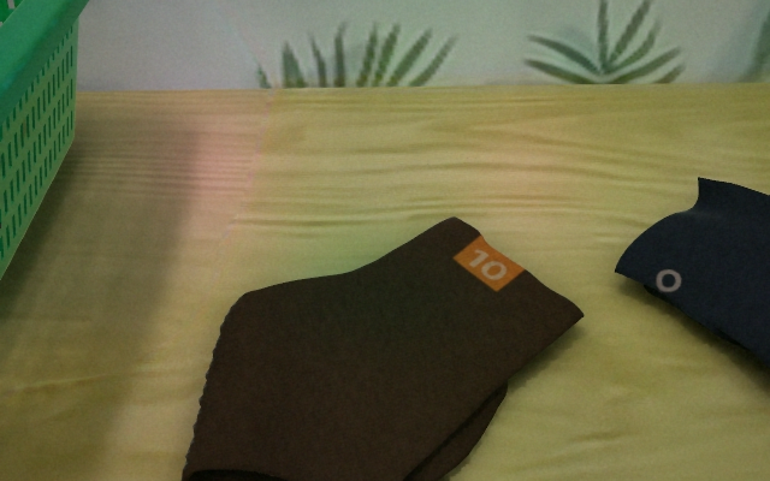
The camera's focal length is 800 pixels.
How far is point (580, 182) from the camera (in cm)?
40.5
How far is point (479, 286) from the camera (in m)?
0.325
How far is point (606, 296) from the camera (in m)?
0.337
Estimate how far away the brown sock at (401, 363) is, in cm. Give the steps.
Physical span ~ 15.2 cm
Edge pixels: (190, 442), (572, 301)
Span in pixels = sqrt((572 - 190)**2 + (442 - 301)**2) = 407 px
Distance = focal length * physical span / span in pixels = 800 * 15.2 / 407 = 29.9 cm
